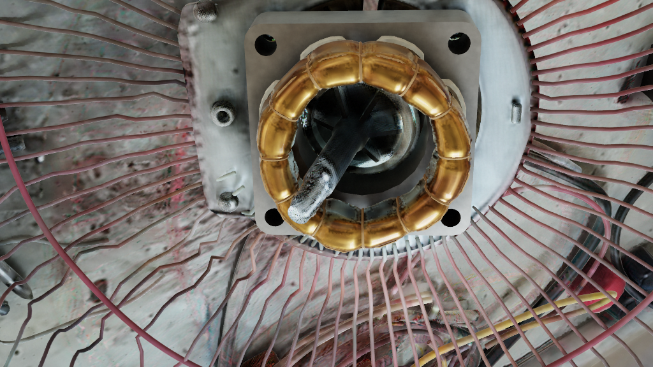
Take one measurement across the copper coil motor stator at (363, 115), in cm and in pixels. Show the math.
Physical span ~ 6.2 cm
Endpoints: (362, 10), (365, 248)
Apparent span = sqrt((365 - 362)**2 + (248 - 10)**2) = 238 px
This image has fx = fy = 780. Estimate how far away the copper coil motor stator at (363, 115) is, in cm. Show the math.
Distance = focal length * physical span / apparent span = 780 * 6.2 / 238 = 20.3 cm
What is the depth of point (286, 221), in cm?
20.6
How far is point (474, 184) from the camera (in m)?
0.238
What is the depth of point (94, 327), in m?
0.307
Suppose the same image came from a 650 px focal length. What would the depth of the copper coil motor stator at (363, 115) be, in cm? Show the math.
Distance = focal length * physical span / apparent span = 650 * 6.2 / 238 = 16.9 cm
